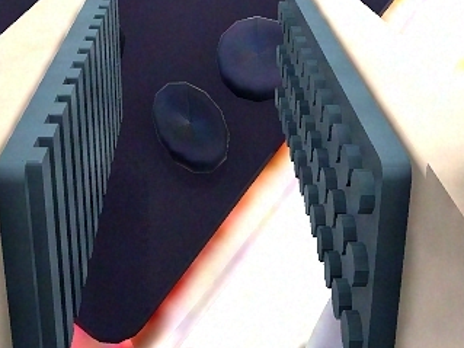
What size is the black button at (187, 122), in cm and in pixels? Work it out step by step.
True size ~ 1.6 cm
Endpoints: (160, 89), (220, 164)
Apparent size = sqrt((220 - 160)**2 + (164 - 89)**2) = 96 px
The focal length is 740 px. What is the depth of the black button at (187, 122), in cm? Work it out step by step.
Depth = focal length * true size / apparent size = 740 * 1.6 / 96 = 12.3 cm
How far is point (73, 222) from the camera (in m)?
0.062
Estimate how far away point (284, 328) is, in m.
0.116
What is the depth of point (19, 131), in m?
0.054
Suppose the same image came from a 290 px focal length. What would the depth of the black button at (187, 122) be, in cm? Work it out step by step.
Depth = focal length * true size / apparent size = 290 * 1.6 / 96 = 4.8 cm
